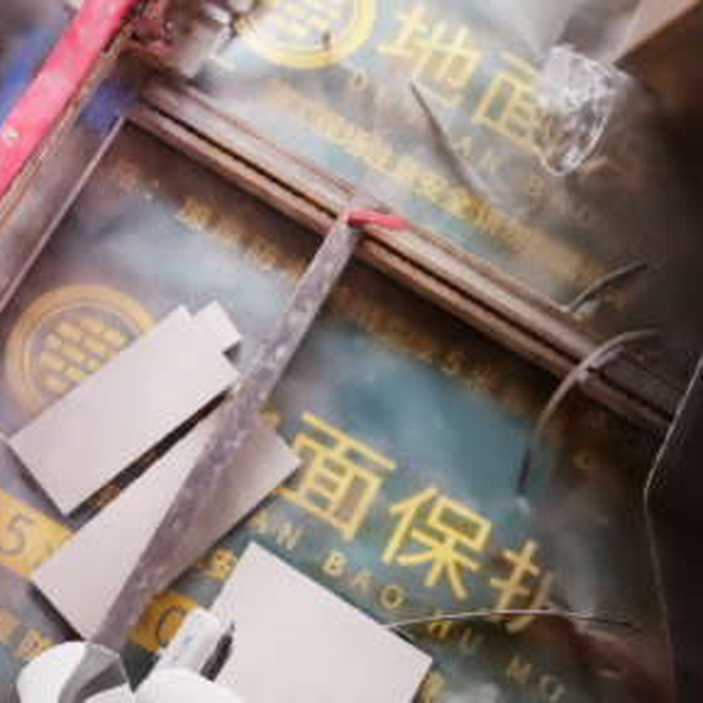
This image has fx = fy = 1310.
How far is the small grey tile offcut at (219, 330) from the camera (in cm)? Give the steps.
True size ≈ 5.2 cm
Endpoints: (203, 307), (231, 346)
Size in the image = √((231 − 203)² + (346 − 307)²) = 48 px
Depth = focal length × true size ÷ size in the image = 1310 × 5.2 ÷ 48 = 141.9 cm
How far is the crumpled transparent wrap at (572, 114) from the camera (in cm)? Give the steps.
True size ≈ 8.6 cm
Endpoints: (535, 95), (602, 129)
Size in the image = √((602 − 535)² + (129 − 95)²) = 75 px
Depth = focal length × true size ÷ size in the image = 1310 × 8.6 ÷ 75 = 150.2 cm
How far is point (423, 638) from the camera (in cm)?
138.1
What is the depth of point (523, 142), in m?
1.503
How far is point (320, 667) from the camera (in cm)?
134.8
